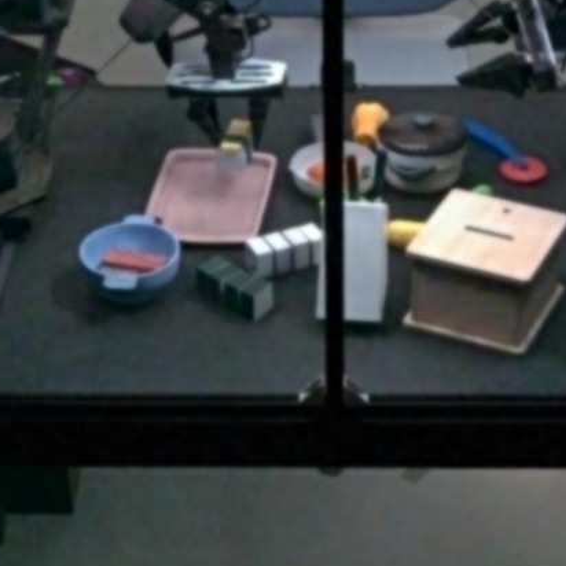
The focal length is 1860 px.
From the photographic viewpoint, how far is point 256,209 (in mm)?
2392

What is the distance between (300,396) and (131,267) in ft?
1.020

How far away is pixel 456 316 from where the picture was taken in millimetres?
2139

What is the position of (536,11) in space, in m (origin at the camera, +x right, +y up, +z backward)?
(0.306, 0.327, -2.248)

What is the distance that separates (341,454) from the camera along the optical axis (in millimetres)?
2100

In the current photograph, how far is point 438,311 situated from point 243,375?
238mm

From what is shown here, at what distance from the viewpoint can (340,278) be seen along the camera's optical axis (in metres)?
1.937

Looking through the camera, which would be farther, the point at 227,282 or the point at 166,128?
the point at 166,128

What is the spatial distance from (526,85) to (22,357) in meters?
0.675

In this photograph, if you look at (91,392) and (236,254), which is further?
(236,254)

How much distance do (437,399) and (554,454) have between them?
15.8 centimetres

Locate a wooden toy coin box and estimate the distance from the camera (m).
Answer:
(471, 265), 2.086 m

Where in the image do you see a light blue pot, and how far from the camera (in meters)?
(131, 232), 2.281 meters

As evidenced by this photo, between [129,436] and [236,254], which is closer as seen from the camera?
[129,436]

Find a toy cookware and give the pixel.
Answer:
(437, 129)

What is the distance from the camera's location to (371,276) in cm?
215.0

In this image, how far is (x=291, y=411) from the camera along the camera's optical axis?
2.045 meters

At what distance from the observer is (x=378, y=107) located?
251.4 cm

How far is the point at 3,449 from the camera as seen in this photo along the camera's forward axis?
2110 mm

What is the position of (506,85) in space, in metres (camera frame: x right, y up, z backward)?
(0.266, 0.235, -2.222)
